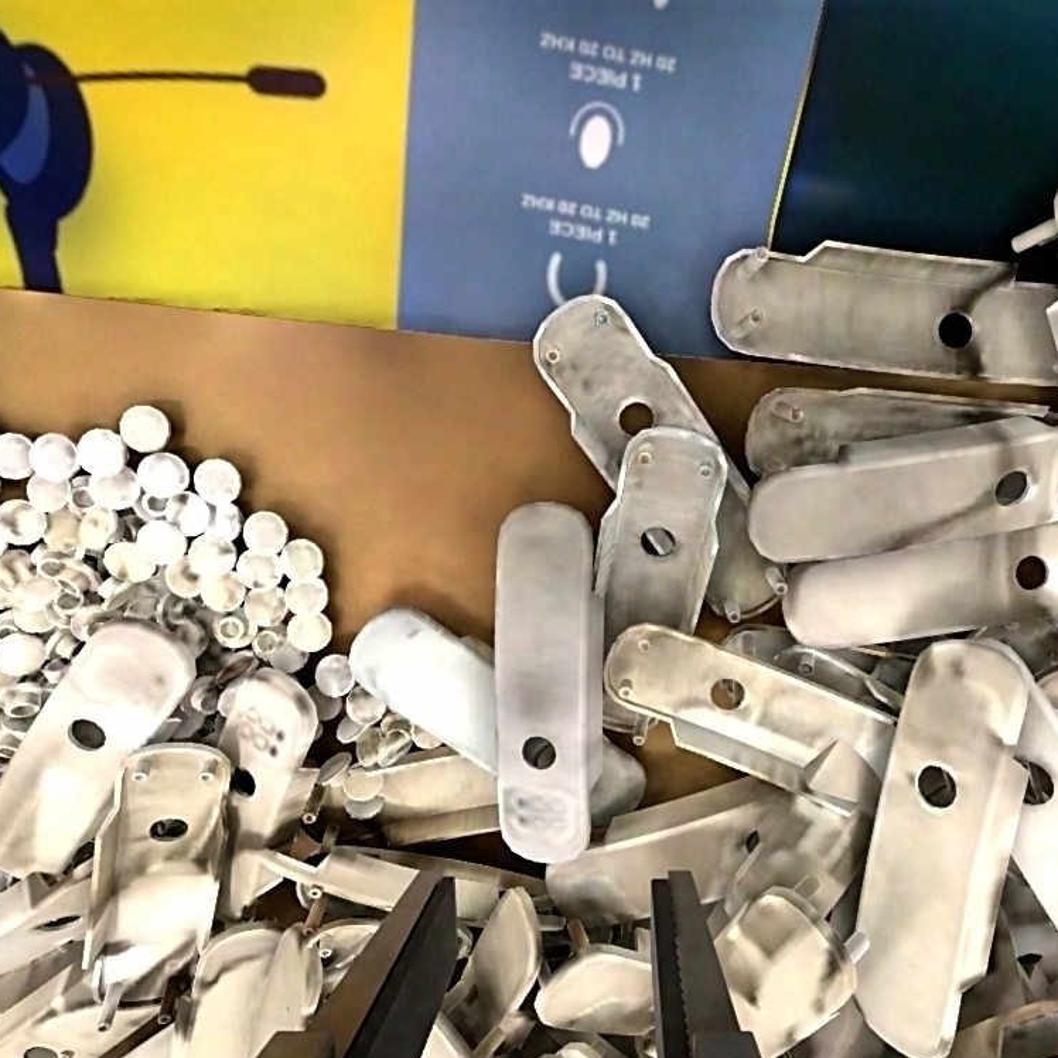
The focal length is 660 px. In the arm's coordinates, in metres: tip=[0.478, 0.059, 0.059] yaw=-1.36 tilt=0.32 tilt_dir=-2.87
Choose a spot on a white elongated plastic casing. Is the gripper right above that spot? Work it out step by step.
White elongated plastic casing: pixel (546, 630)
Going straight down, the gripper lands at: (571, 741)
Gap right in the image ≈ -0.006 m
Gap up in the image ≈ 0.027 m
Image right, in the arm's axes = (cos(yaw), sin(yaw)) = (cos(-1.36), sin(-1.36)) = (0.209, -0.978)
Image up, in the arm's axes = (-sin(yaw), cos(yaw)) = (0.978, 0.209)
Move = gap right × image right + gap up × image up = -0.006 × (0.209, -0.978) + 0.027 × (0.978, 0.209) = (0.025, 0.012) m
Goal = tip + move = (0.478, 0.059) + (0.025, 0.012) = (0.503, 0.071) m
Length of the move = √(0.025² + 0.012²) = 0.028 m
Lined up (within 0.02 m)? 0.028 ≥ 0.02, so no
